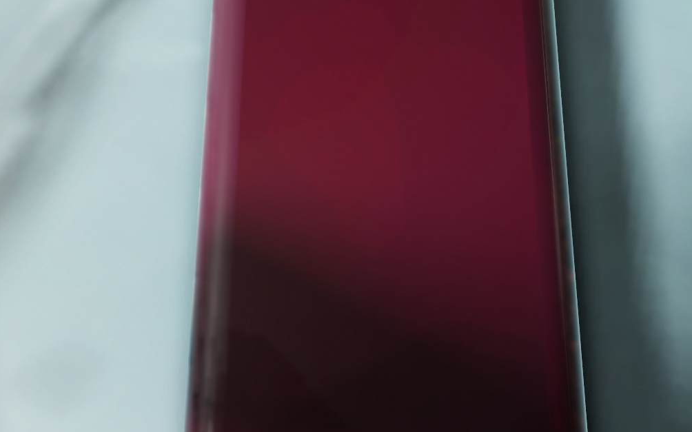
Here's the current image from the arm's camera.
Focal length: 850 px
In this image, the depth of point (215, 5) is roughly 11.3 cm.
As the crow flies, point (38, 399) to point (280, 165) is 4.6 cm.
Looking through the camera, point (512, 258) is about 9.9 cm away.
A string stretched from point (512, 258) to point (670, 378) would measure 3.2 cm.
